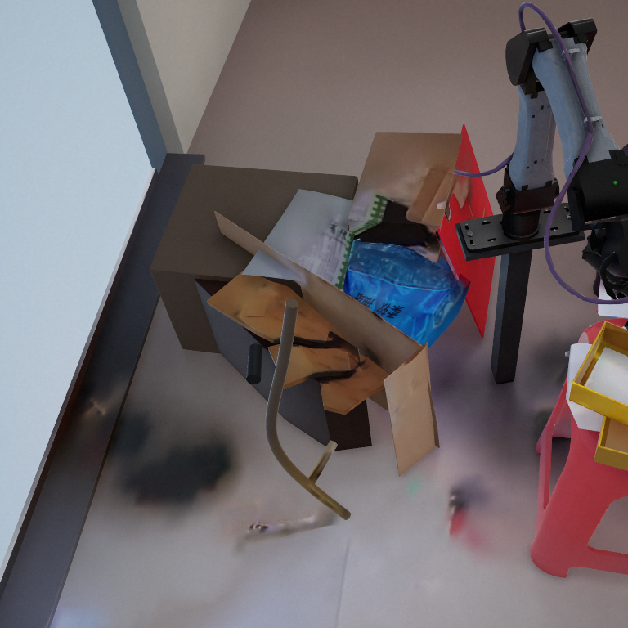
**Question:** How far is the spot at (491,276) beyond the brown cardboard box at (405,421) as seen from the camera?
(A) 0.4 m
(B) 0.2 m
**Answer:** A

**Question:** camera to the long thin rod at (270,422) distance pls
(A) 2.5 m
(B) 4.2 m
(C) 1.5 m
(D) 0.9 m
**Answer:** C

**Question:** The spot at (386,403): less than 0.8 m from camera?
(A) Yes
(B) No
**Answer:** B

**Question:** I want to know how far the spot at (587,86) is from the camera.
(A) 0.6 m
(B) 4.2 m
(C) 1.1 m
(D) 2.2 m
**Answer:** C

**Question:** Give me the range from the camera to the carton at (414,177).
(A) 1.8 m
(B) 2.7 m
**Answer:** A

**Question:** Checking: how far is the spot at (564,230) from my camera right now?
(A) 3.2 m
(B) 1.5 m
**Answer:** B

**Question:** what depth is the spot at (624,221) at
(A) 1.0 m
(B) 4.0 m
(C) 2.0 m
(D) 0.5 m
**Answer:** A

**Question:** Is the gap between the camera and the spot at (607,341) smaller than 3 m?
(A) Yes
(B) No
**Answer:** A

